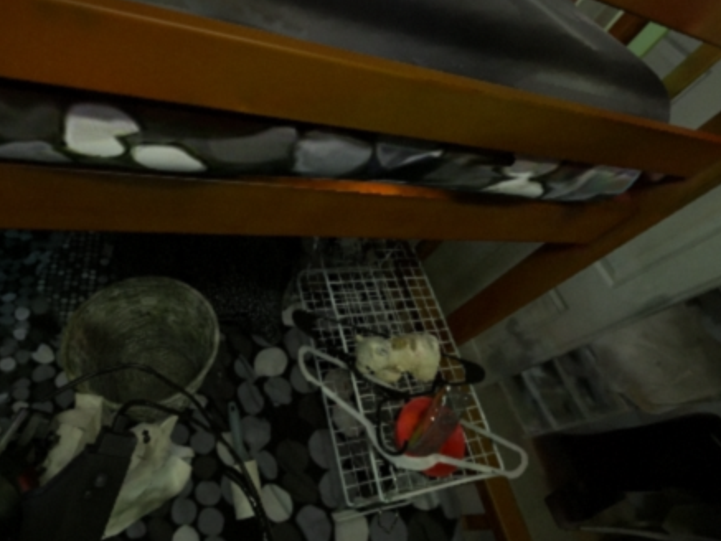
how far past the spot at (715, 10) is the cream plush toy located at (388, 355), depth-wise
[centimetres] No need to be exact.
32 centimeters farther.
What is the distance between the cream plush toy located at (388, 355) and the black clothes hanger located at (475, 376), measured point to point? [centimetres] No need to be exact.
approx 23 centimeters
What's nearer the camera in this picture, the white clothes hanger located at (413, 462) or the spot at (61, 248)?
The white clothes hanger located at (413, 462), I think.
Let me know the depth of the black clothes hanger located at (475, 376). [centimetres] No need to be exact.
The depth is 82 centimeters.
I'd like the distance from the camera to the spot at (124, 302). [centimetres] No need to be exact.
Maybe 77 centimeters.
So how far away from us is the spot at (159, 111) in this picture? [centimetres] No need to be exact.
It's roughly 29 centimeters from the lens.
